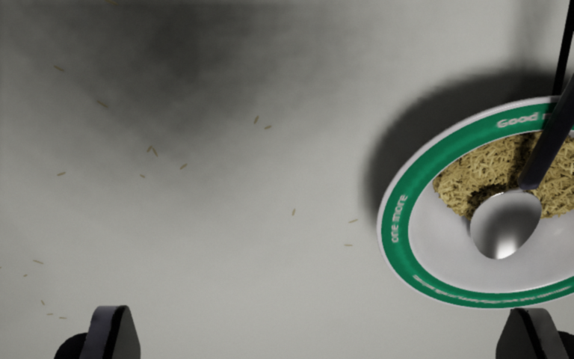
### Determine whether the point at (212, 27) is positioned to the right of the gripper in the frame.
No.

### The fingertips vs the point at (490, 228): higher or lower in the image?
Lower.

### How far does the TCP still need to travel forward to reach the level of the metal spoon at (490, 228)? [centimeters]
17 centimetres.

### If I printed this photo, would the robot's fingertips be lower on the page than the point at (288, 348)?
No.

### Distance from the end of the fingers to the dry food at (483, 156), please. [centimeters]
21 centimetres.

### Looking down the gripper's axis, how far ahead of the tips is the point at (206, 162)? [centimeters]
19 centimetres.

